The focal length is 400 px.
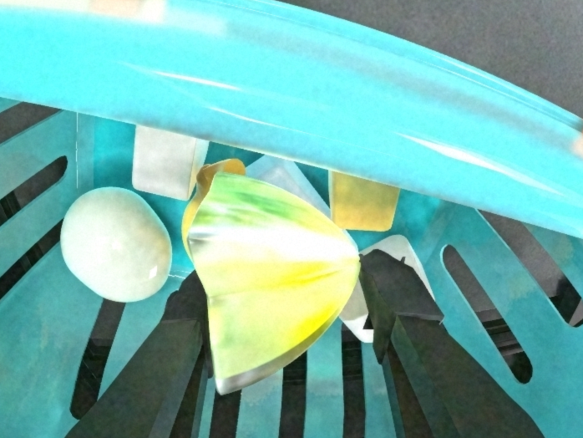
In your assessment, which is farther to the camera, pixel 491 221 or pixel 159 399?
pixel 491 221

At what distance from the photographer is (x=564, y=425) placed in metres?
0.105

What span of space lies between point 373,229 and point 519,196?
0.470 ft

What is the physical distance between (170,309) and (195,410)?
0.087 feet

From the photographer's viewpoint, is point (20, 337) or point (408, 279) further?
point (20, 337)

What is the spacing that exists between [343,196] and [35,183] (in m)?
0.160

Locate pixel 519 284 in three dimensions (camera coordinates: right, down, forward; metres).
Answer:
(0.091, 0.027, 0.139)

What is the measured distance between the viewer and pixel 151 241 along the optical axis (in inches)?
6.25

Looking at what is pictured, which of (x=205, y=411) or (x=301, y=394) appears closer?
(x=205, y=411)

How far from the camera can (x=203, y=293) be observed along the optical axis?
3.82 inches

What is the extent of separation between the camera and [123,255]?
14.8 cm

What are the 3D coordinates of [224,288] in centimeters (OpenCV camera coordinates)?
(-1.4, 1.4, 8.0)

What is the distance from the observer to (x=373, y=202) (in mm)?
154

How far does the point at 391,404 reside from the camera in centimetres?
9.5

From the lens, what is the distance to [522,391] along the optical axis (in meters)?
0.128

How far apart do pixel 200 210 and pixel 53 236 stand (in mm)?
173

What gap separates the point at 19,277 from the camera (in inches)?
7.95
